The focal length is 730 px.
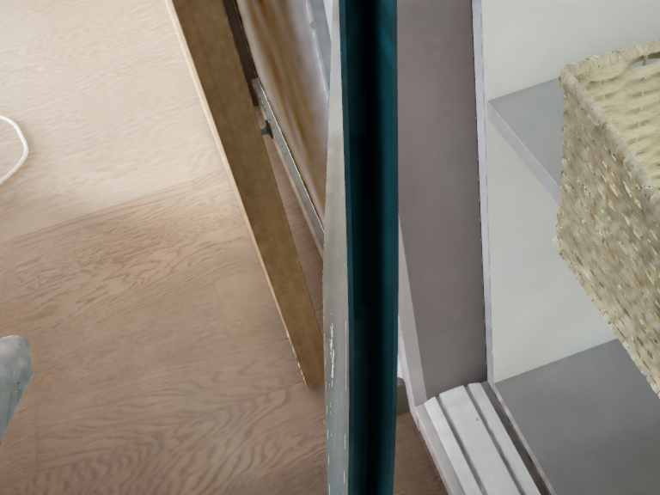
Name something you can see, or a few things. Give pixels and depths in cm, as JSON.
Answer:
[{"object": "wooden door", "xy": [272, 235], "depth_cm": 84.4}]

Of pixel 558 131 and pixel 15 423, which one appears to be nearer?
pixel 558 131

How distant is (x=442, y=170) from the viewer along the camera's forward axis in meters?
0.69

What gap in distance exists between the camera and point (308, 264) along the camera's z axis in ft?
4.12

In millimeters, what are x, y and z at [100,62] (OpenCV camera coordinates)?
(-591, -476, 1882)

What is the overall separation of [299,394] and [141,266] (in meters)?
0.43

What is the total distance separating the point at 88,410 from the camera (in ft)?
3.69

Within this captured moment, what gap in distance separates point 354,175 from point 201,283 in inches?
47.30

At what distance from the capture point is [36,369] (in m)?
1.20

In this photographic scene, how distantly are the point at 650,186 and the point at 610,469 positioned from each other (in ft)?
1.95

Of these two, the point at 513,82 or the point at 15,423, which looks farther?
the point at 15,423

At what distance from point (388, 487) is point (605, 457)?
0.83 metres

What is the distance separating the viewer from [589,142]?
15.82 inches

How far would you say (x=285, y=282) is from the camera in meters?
0.90

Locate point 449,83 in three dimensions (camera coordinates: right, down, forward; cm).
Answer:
(10.3, -14.1, 63.1)

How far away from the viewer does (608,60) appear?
0.41m

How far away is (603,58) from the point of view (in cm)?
41.1

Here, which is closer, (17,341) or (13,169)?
(17,341)
